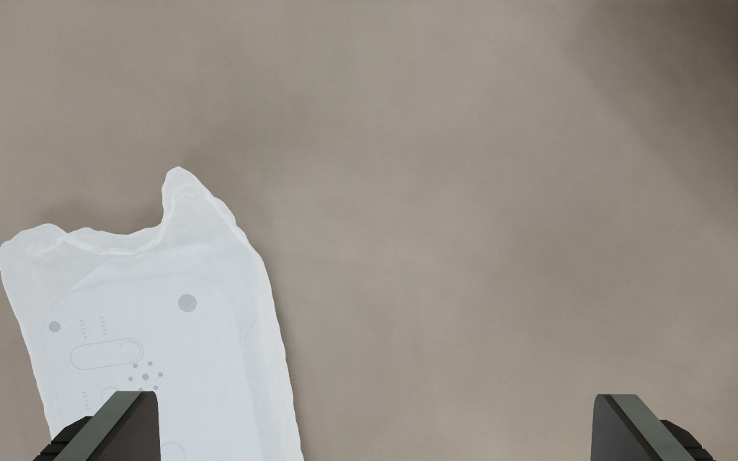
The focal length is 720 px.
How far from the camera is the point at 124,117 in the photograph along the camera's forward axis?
0.919 feet

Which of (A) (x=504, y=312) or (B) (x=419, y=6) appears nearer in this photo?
(B) (x=419, y=6)

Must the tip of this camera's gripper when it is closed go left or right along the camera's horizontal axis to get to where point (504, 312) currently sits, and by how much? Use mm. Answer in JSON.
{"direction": "right", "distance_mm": 56}

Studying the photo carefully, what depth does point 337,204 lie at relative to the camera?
11.44 inches

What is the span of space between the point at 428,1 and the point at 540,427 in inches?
7.27

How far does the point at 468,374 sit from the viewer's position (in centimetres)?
30.7

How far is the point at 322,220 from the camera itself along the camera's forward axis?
292 millimetres

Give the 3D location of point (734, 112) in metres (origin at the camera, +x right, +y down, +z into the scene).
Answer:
(0.147, -0.048, 0.292)

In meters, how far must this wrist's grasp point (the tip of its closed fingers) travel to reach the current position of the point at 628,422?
0.050

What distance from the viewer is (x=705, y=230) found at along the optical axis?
300 millimetres

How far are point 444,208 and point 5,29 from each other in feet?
0.596

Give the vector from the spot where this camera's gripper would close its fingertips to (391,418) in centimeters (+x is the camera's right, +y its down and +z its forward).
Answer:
(0.8, 4.1, 16.1)

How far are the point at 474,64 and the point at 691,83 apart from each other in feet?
0.288

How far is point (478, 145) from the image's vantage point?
0.289m

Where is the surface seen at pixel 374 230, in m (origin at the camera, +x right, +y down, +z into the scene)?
(0.002, 0.000, 0.294)

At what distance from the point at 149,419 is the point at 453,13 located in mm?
200

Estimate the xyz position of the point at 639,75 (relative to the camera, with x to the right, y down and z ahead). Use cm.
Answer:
(10.8, -6.1, 28.7)

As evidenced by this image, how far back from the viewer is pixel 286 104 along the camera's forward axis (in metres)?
0.282

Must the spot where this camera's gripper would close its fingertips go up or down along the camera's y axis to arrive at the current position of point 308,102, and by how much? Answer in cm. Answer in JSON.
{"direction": "up", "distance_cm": 9.0}

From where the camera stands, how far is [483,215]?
0.295 metres

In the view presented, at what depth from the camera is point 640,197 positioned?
29.6cm

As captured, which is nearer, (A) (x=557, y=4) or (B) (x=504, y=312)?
(A) (x=557, y=4)

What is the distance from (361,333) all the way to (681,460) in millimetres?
198

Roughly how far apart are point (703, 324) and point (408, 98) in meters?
0.159

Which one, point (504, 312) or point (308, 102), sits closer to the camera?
point (308, 102)
